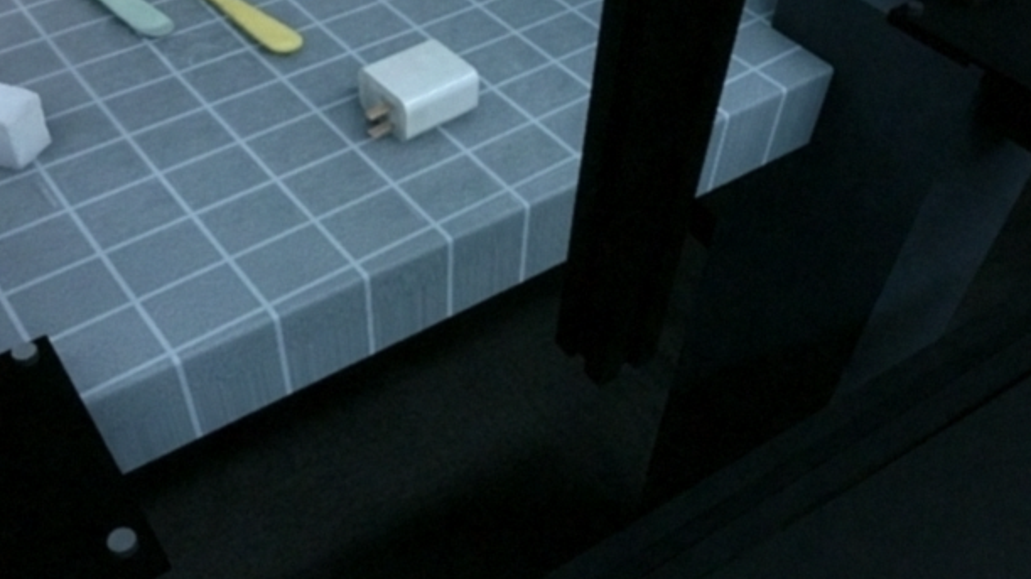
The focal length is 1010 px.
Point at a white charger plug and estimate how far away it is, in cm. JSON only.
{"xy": [431, 88], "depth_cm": 53.9}
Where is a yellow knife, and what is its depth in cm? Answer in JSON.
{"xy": [277, 43], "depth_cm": 60.0}
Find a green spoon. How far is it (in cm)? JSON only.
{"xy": [151, 19], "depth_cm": 61.3}
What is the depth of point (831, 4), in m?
0.601
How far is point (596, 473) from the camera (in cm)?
126.6
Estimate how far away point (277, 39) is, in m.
0.602
